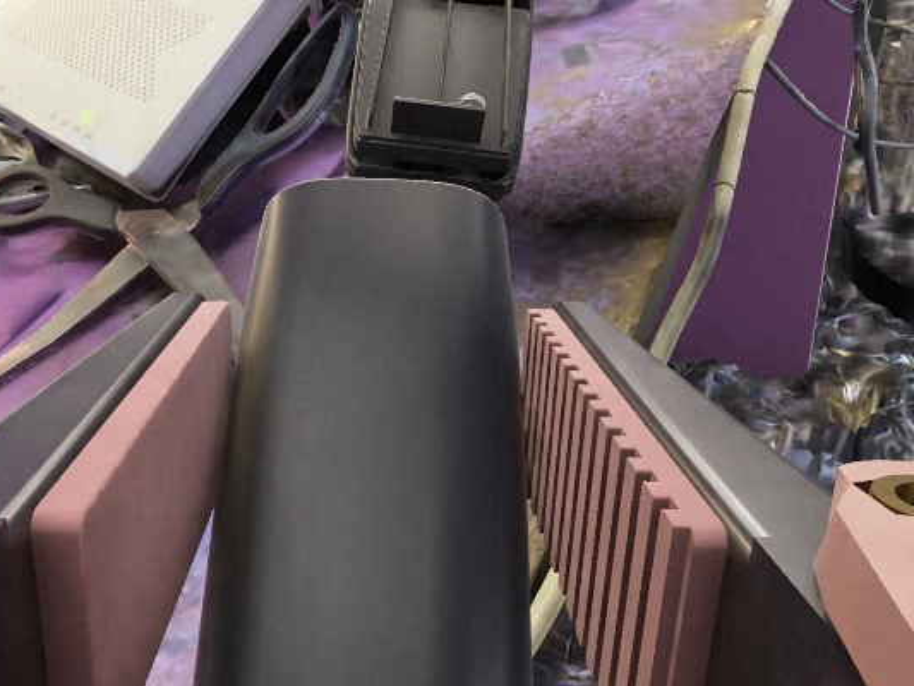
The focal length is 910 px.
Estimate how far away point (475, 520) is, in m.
0.088
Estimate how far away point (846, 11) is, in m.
0.637
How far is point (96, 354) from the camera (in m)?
0.080
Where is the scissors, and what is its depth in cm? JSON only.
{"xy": [175, 258], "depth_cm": 35.9}
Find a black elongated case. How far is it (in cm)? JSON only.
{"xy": [376, 553], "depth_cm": 8.5}
